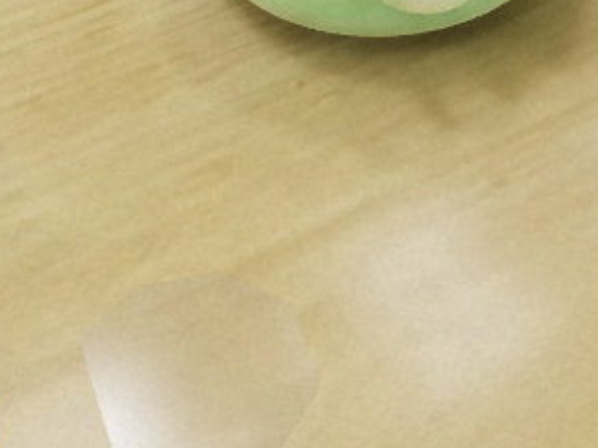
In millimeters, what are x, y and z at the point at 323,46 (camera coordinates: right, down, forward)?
(9, -64, 273)

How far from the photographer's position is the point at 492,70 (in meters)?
0.26

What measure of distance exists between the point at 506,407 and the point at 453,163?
0.08m

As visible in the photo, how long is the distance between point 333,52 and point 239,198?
0.07m

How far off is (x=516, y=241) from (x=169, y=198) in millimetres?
104

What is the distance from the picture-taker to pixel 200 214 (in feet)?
0.75

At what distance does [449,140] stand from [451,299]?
59 mm

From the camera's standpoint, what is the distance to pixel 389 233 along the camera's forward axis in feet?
0.72

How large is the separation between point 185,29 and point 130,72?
0.03 metres

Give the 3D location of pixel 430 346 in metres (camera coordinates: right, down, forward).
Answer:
(0.034, 0.032, 0.196)

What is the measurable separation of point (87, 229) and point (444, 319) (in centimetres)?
10.9

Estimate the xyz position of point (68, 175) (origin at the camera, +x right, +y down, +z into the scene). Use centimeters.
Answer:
(-7.4, -1.5, 24.1)

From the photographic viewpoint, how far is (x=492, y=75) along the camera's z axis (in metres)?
0.26

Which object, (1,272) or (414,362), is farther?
(1,272)

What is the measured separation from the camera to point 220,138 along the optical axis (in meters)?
0.25

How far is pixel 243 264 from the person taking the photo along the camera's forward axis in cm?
21.5

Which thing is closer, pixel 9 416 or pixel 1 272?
pixel 9 416

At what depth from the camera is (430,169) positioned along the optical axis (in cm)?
23.3

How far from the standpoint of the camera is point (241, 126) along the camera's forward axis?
0.820 ft

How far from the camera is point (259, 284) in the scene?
21.1cm
